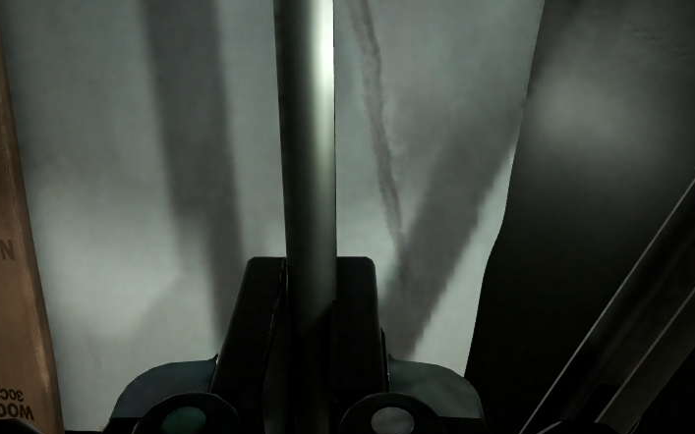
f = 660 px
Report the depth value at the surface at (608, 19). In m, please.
0.143 m
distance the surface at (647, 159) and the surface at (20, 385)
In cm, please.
16.6 cm
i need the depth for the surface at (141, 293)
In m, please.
0.170 m
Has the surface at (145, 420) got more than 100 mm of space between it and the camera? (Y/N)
N
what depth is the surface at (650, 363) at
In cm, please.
10.5 cm
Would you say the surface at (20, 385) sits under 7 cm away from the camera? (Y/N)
N
